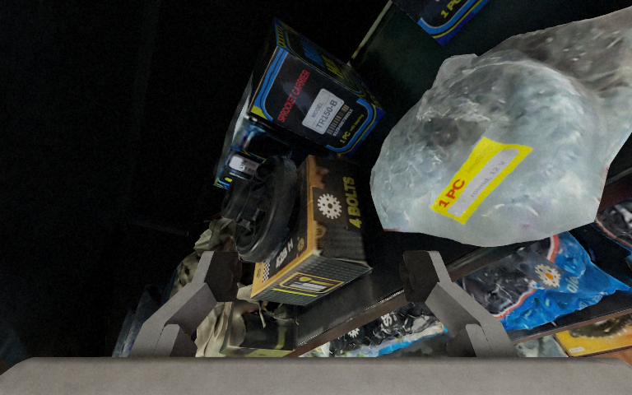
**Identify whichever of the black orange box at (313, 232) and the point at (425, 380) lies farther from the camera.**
black orange box at (313, 232)

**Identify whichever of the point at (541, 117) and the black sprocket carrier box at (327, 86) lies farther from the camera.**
black sprocket carrier box at (327, 86)

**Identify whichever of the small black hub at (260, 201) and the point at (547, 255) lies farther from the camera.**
point at (547, 255)

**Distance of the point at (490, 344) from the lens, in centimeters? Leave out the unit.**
8.9

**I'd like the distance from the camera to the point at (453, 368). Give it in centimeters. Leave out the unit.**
7.8

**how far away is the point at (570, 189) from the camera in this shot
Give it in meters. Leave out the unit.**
0.109

